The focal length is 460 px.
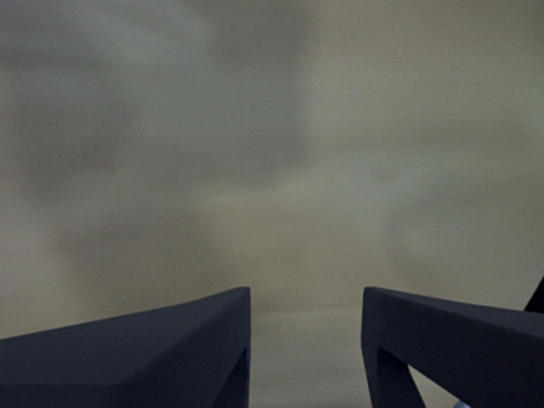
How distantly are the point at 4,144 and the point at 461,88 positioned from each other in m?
0.19

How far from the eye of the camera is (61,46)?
0.18 m

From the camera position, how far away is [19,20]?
181mm

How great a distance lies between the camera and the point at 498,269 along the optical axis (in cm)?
20.9

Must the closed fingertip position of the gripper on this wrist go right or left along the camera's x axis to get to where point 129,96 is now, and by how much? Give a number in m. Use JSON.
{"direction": "left", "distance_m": 0.066}

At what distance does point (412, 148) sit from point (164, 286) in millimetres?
126

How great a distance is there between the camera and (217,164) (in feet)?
0.64

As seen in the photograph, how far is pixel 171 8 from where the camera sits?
18.0 centimetres

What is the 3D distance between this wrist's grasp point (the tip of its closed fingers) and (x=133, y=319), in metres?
0.06

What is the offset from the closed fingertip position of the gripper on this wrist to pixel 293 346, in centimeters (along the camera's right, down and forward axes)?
(0.3, 4.4, 11.9)

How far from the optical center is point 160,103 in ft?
0.62

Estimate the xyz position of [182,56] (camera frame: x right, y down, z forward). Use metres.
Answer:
(-0.036, -0.059, 0.185)

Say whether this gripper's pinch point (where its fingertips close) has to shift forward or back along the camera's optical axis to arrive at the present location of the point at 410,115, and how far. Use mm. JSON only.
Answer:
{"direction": "forward", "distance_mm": 91}

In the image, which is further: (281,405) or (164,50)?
(281,405)

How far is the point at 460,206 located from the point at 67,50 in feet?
0.58

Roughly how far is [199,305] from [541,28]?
188mm

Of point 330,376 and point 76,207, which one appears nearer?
point 76,207

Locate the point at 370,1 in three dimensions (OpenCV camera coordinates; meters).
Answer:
(0.038, -0.079, 0.180)

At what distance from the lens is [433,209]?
202 mm

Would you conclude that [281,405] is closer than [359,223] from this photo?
No

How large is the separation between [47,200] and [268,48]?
0.379 ft

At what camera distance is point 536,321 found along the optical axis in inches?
1.84

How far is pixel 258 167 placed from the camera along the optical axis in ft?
0.65

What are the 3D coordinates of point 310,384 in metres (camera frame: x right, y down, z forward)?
(0.019, 0.089, 0.225)

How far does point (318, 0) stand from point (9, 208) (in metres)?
0.16
